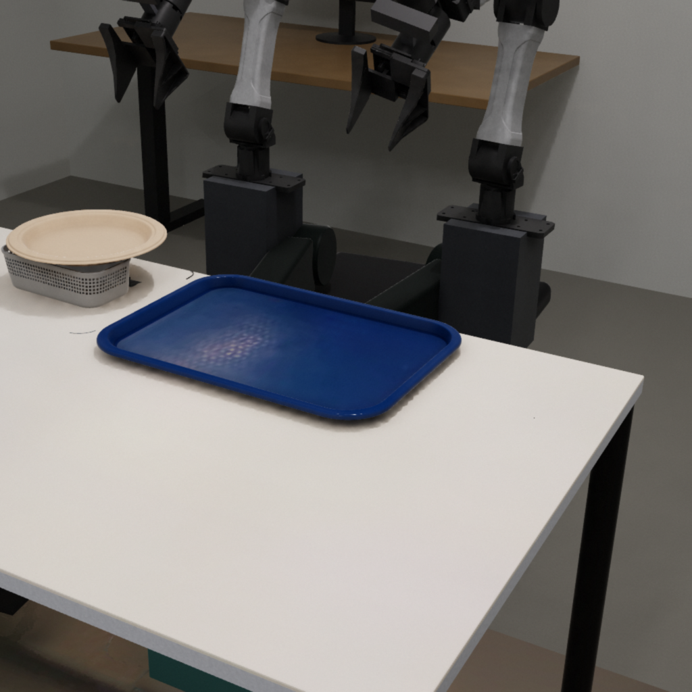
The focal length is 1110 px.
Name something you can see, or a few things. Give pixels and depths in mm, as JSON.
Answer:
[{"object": "blue tray", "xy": [343, 343], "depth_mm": 1458}, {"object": "beige plate", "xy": [90, 236], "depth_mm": 1642}]

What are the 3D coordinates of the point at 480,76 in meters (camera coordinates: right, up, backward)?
(0.384, 0.769, -3.163)

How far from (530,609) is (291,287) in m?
0.923

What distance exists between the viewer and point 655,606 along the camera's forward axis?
2.165m

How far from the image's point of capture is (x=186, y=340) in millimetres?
1457

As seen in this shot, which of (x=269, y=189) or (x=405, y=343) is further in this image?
(x=269, y=189)

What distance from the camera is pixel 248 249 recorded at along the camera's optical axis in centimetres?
214.3

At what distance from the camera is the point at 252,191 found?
208.9 centimetres

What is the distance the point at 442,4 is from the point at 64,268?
2.166 ft

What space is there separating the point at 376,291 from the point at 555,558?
666 millimetres

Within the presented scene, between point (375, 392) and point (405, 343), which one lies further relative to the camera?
point (405, 343)

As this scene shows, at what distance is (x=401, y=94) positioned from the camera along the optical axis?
161.4cm

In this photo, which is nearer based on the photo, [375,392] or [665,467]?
[375,392]

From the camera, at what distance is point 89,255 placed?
1.572m

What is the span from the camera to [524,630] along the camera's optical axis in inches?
82.37

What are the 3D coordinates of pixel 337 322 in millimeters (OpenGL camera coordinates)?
(-12, 32, -1520)

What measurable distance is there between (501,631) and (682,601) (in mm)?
383

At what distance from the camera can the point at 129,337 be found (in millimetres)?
1461
